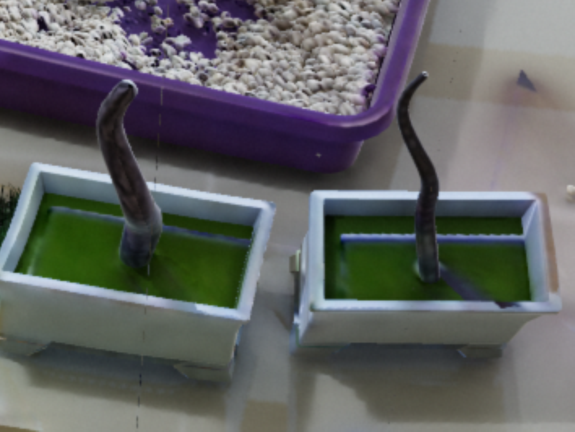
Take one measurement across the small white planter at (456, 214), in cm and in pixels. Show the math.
True size ≈ 10.3 cm
Opposite edges: (308, 213), (550, 215)
Apparent size = √((550 − 308)² + (215 − 213)²) = 242 px
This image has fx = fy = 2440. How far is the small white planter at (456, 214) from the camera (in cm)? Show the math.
Distance from the camera = focal length × true size ÷ apparent size = 2440 × 10.3 ÷ 242 = 103.9 cm
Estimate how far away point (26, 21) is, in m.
1.174
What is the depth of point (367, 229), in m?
1.040
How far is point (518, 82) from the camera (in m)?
1.177
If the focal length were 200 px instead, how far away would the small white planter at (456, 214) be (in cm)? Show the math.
Distance from the camera = focal length × true size ÷ apparent size = 200 × 10.3 ÷ 242 = 8.5 cm
